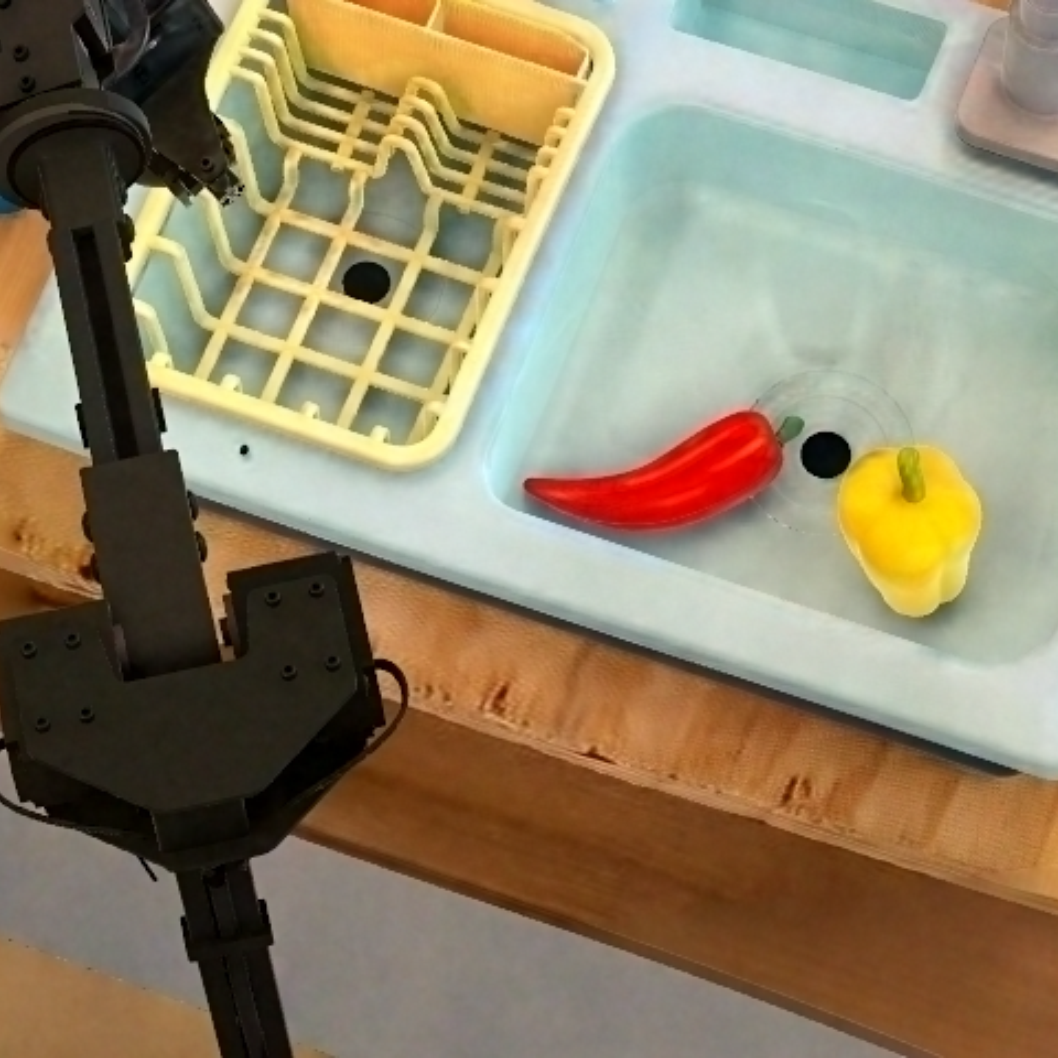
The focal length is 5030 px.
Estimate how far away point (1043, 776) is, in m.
1.640
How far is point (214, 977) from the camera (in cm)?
141.9
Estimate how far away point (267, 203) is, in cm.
178.6
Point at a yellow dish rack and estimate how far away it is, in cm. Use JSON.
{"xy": [545, 102], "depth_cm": 175.5}
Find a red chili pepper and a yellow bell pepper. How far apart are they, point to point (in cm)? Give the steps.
Red chili pepper: pixel (726, 459), depth ≈ 171.8 cm
Yellow bell pepper: pixel (913, 565), depth ≈ 166.5 cm
Difference across the image ≈ 6.9 cm
Depth difference = 171.8 − 166.5 = 5.3 cm
Total distance = √(difference across the image² + depth difference²) = √(6.9² + 5.3²) = 8.7 cm
